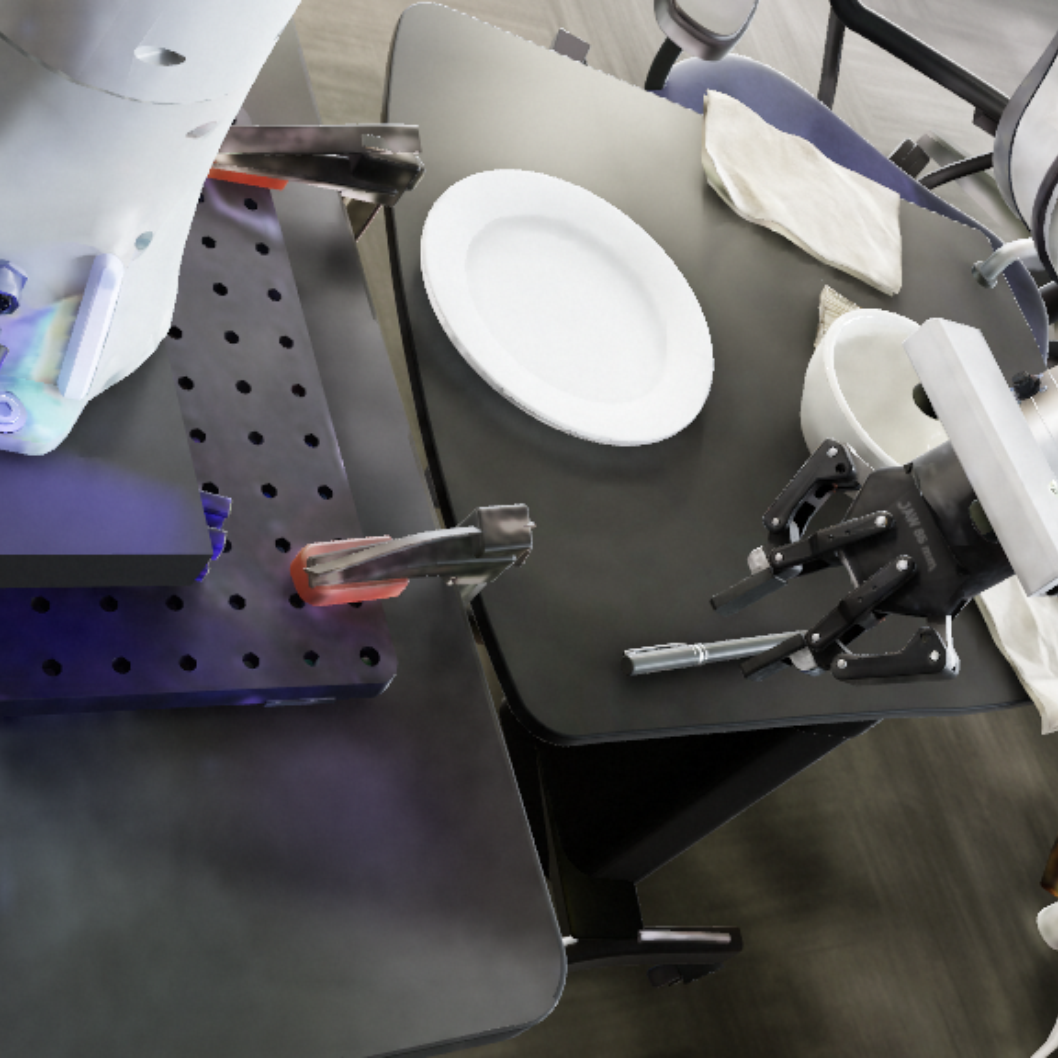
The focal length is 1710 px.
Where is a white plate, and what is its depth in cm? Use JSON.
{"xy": [564, 348], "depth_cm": 97.7}
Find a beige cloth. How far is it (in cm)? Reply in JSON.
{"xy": [856, 223], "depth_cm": 120.2}
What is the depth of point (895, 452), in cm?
107.8
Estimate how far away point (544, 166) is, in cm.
105.8
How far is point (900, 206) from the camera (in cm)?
125.7
